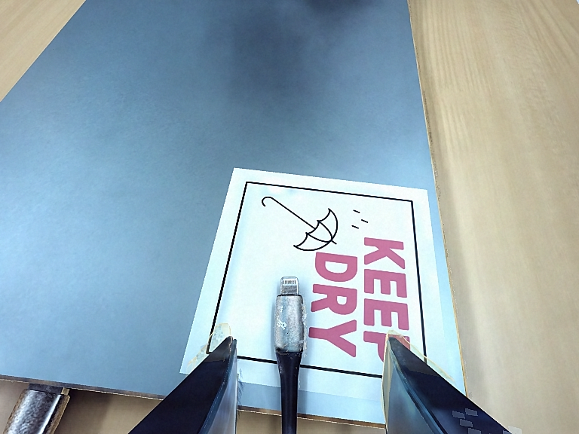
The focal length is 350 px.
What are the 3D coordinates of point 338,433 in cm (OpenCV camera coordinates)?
(1.8, 7.9, 12.6)

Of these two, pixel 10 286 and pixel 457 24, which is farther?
pixel 457 24

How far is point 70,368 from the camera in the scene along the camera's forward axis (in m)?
0.116

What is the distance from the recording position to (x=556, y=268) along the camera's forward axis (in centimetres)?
16.3

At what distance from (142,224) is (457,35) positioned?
10.59 inches

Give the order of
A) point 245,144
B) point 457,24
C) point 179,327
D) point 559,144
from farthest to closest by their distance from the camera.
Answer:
point 457,24 → point 559,144 → point 245,144 → point 179,327

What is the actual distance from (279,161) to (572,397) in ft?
0.502

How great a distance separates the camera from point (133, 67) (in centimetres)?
20.3

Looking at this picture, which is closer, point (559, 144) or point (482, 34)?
point (559, 144)

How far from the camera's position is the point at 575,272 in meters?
0.162

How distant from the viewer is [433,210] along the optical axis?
0.154 m

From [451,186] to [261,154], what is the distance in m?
0.104

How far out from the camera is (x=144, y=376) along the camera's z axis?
0.378ft

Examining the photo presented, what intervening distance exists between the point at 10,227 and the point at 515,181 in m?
0.246

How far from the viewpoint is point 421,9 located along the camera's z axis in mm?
289

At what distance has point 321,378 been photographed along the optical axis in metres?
0.116

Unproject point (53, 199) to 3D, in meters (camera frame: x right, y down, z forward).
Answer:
(-0.103, -0.008, 0.152)
